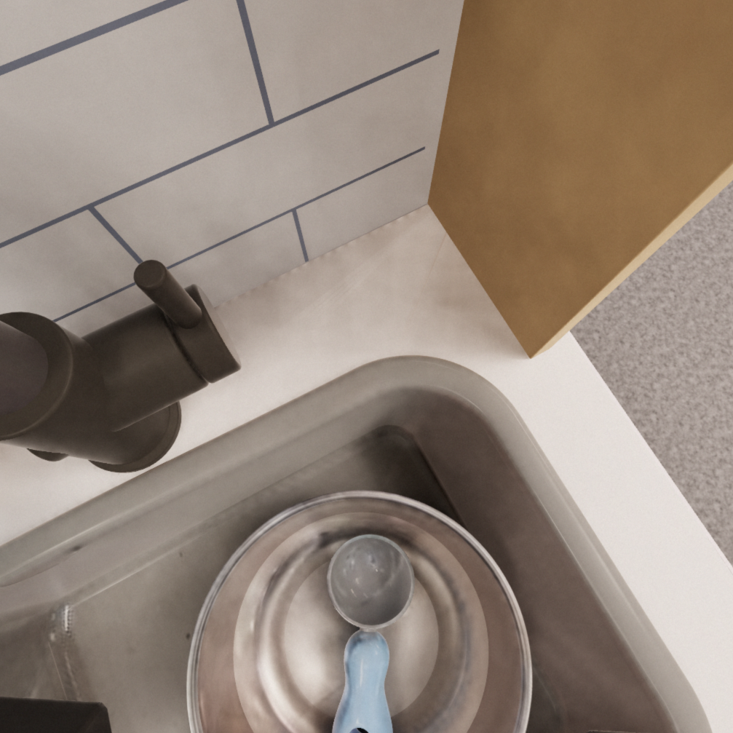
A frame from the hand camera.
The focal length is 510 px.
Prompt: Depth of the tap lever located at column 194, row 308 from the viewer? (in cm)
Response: About 13.4 centimeters

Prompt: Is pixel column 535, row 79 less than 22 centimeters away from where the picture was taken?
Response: Yes

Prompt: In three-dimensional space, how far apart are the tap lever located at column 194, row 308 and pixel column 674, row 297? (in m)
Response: About 0.957 meters

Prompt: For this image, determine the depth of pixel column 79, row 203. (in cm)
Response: About 12.3 centimeters

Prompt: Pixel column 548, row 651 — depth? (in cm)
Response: About 20.7 centimeters

